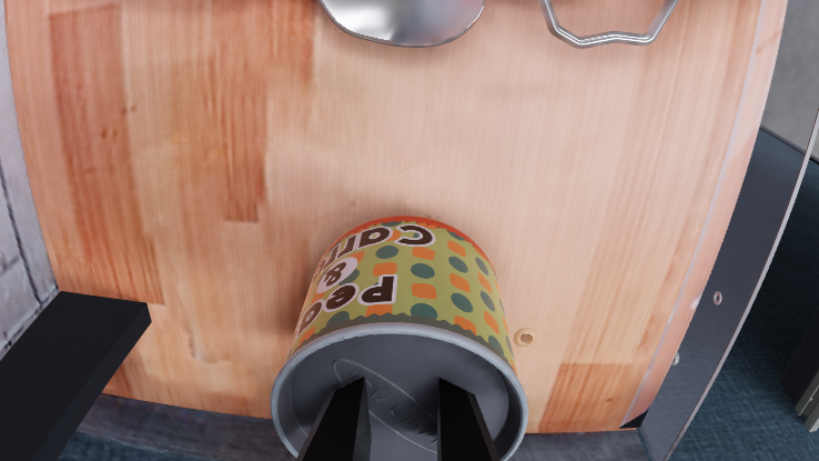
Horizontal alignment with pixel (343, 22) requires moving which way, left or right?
Left
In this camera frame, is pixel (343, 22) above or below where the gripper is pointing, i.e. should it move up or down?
Up
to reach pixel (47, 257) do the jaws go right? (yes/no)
No
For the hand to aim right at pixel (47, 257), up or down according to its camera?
Up
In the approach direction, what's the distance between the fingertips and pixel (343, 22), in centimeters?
4.8 cm
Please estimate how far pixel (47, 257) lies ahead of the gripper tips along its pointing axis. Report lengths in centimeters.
5.4 cm
